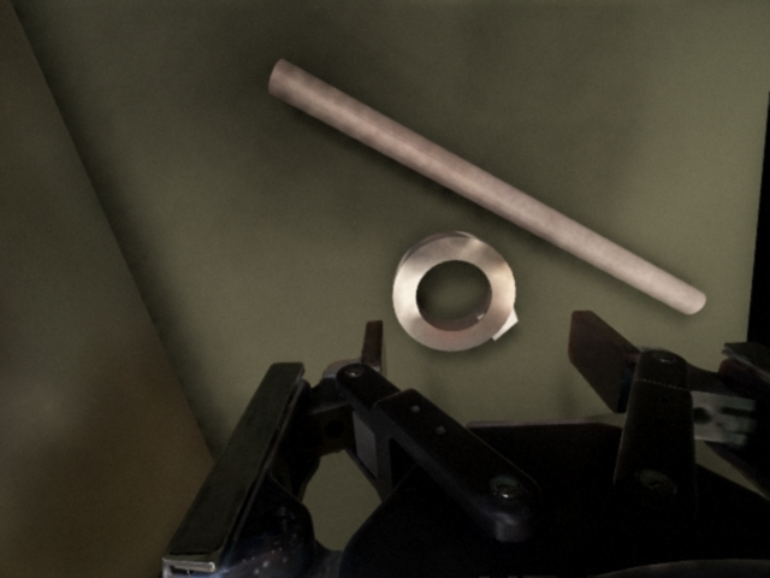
how much do we shift the wrist sideways to center the fingers on the grey metal ring @ 492,322
Answer in a sentence. -> Measured left/right from the fingertips, the grey metal ring @ 492,322 sits 2.1 cm to the right.
How far must the end effector move forward until its tips are level with the long pinkish-grey rod @ 502,194? Answer in a sentence. -> Moving straight along its axis, the tool tip reaches the level of the long pinkish-grey rod @ 502,194 after 4.8 cm.
What translation, sideways and vertical only, points the jaws at the long pinkish-grey rod @ 502,194? Answer in a sentence. -> In the plane perpendicular to the gripper's axis, the tool must move to align with the long pinkish-grey rod @ 502,194 by 2.0 cm to the right and 5.0 cm up.
